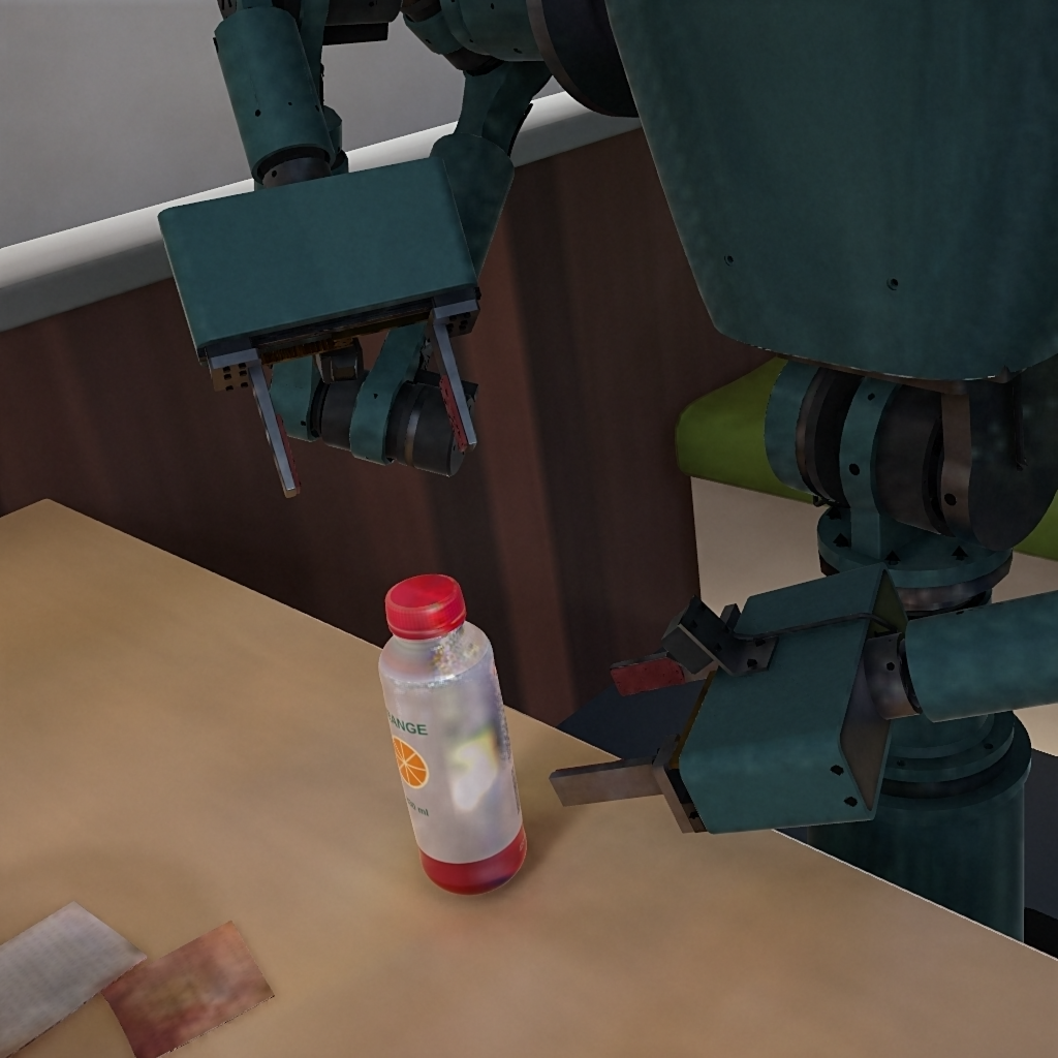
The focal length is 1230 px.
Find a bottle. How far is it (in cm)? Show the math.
Pixel: (459, 782)
Edge pixels: (399, 771), (511, 749)
Apparent size = √((511 - 399)² + (771 - 749)²) = 114 px
Real size ≈ 6.1 cm
Depth = focal length × real size / apparent size = 1230 × 6.1 / 114 = 65.8 cm
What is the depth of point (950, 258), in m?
0.610
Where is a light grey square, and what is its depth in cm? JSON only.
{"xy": [36, 1000], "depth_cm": 67.2}
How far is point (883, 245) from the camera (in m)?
0.631
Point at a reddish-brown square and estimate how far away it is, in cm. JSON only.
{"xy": [209, 997], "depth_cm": 65.8}
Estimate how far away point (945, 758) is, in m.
0.831
